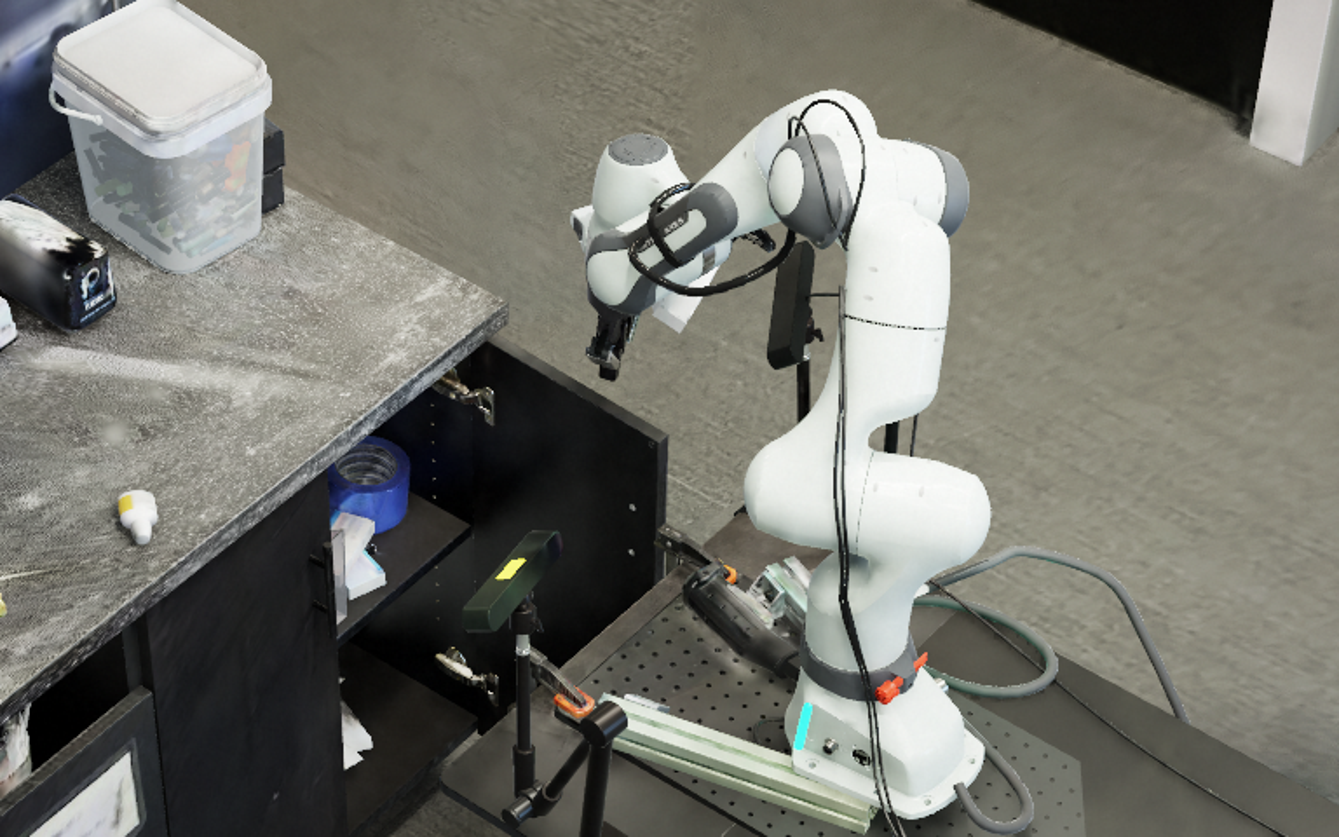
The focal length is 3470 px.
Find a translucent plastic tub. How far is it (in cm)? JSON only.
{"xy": [206, 192], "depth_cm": 424.4}
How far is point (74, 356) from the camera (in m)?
4.187
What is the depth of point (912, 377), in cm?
353.8
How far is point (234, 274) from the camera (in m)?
4.310
